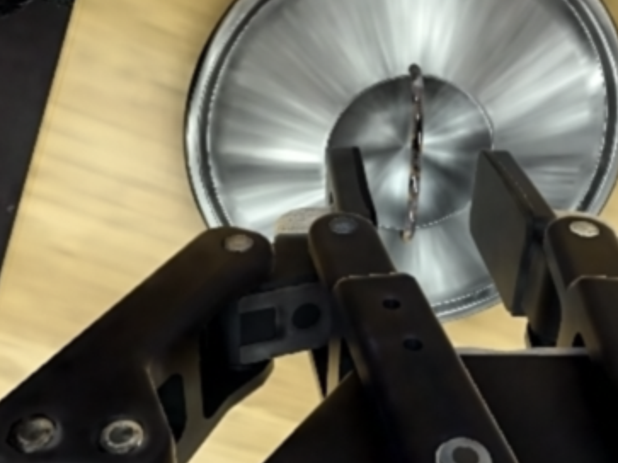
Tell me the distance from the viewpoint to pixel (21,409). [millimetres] 85
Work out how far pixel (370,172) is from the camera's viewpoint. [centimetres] 20.1
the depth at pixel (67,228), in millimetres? 213
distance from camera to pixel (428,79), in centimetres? 18.4
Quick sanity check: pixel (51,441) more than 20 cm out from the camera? No.
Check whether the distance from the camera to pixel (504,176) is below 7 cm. No.
